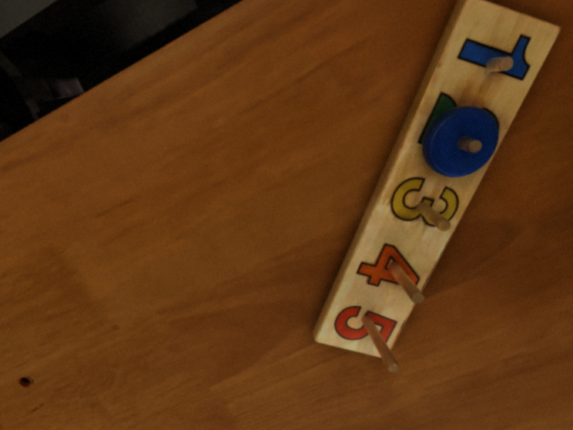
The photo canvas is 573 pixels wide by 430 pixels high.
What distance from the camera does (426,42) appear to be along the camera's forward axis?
0.859 ft

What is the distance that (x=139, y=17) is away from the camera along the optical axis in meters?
0.811

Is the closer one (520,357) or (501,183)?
(501,183)

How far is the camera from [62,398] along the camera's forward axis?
29.2 centimetres

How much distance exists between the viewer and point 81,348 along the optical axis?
28.2 cm

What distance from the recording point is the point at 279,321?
0.301 metres

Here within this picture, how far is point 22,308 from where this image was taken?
266 millimetres

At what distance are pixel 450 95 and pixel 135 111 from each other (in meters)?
0.176

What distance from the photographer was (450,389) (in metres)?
0.342

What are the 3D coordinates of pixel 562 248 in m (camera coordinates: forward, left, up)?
(0.317, -0.177, -0.025)

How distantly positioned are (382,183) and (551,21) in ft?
0.389

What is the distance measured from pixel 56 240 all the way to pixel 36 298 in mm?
48

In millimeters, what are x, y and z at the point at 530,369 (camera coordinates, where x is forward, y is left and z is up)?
(346, -179, -118)

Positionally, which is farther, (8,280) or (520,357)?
(520,357)

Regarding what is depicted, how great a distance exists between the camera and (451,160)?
0.260 metres

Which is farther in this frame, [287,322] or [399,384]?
[399,384]

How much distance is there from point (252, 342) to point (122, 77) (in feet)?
0.641
